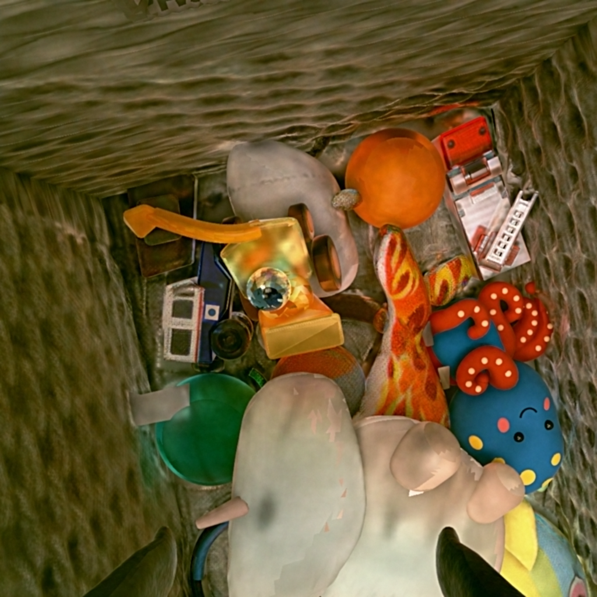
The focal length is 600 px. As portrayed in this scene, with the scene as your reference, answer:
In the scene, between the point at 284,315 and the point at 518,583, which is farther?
the point at 518,583

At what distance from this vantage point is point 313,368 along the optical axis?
46.5 cm

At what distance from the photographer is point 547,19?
12.84 inches

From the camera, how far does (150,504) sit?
0.463 meters

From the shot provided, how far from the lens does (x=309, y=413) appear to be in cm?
35.8

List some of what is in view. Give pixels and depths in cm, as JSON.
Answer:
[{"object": "yellow-orange toy", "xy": [287, 326], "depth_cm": 39.8}, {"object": "orange ball", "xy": [383, 162], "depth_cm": 43.4}, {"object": "orange flame patterned plush toy", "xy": [398, 378], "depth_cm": 46.3}]

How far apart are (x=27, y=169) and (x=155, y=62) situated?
0.154m

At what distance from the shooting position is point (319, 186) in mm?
439

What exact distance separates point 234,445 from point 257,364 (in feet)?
0.283

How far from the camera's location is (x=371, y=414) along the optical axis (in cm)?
45.6

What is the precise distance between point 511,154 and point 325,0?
0.292 metres

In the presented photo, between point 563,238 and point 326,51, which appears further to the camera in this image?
point 563,238

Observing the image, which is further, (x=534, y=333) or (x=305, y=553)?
(x=534, y=333)

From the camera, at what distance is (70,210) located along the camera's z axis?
1.407 feet

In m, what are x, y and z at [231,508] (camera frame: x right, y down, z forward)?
(-0.041, 0.130, 0.371)

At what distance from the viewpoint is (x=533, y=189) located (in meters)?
0.451

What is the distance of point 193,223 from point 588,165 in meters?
0.258

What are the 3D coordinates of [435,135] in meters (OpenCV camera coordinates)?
(0.116, -0.138, 0.506)
